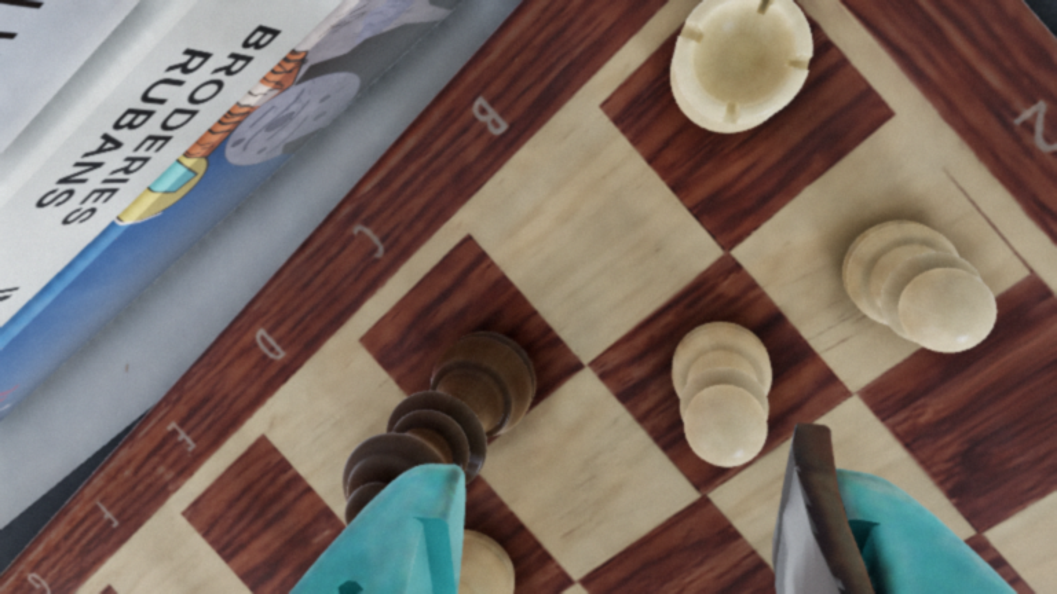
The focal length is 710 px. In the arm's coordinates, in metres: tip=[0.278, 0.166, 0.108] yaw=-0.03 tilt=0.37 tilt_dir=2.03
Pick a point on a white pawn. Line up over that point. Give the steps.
White pawn: at (709, 355)
Where the gripper would land: (679, 313)
Offset right in the picture ≈ 0.005 m
Offset up in the picture ≈ -0.004 m
Picture right, in the arm's axes = (cos(yaw), sin(yaw)) = (cos(-0.03), sin(-0.03)) = (1.000, -0.030)
Picture up, in the arm's axes = (-sin(yaw), cos(yaw)) = (0.030, 1.000)
Move = offset right × picture right + offset up × picture up = 0.005 × (1.000, -0.030) + (-0.004) × (0.030, 1.000) = (0.005, -0.004) m
Target = tip + move = (0.278, 0.166) + (0.005, -0.004) = (0.283, 0.162) m
Length of the move = √(0.005² + (-0.004)²) = 0.006 m
Already lined up (within 0.02 m)? 0.006 < 0.02, so yes
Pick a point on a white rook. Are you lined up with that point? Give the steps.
White rook: at (741, 83)
Where the gripper would land: (679, 313)
Offset right in the picture ≈ 0.006 m
Offset up in the picture ≈ 0.036 m
Picture right, in the arm's axes = (cos(yaw), sin(yaw)) = (cos(-0.03), sin(-0.03)) = (1.000, -0.030)
Picture up, in the arm's axes = (-sin(yaw), cos(yaw)) = (0.030, 1.000)
Move = offset right × picture right + offset up × picture up = 0.006 × (1.000, -0.030) + 0.036 × (0.030, 1.000) = (0.007, 0.036) m
Target = tip + move = (0.278, 0.166) + (0.007, 0.036) = (0.285, 0.202) m
Length of the move = √(0.007² + 0.036²) = 0.037 m
Lined up (within 0.02 m)? 0.037 ≥ 0.02, so no
